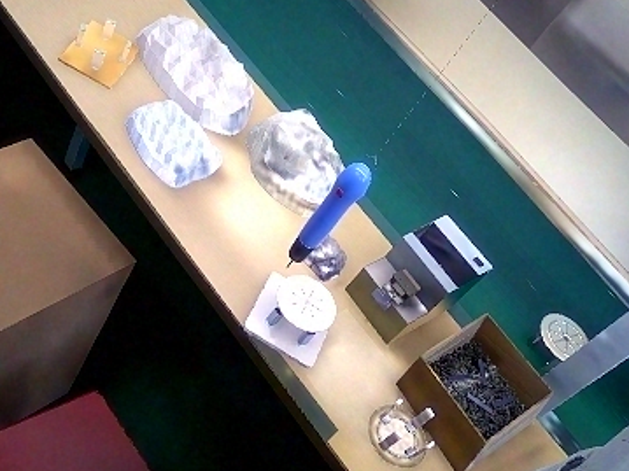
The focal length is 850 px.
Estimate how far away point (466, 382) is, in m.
1.500
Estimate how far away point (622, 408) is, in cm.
164.1
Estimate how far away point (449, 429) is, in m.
1.404
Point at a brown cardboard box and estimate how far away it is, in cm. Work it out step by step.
Position in the image: (412, 384)
Opposite edges: (438, 344), (509, 439)
Size in the image = sqrt((509 - 438)**2 + (439 - 344)**2) = 119 px
Real size ~ 20.0 cm
Distance = focal length * real size / size in the image = 850 * 20.0 / 119 = 142.9 cm
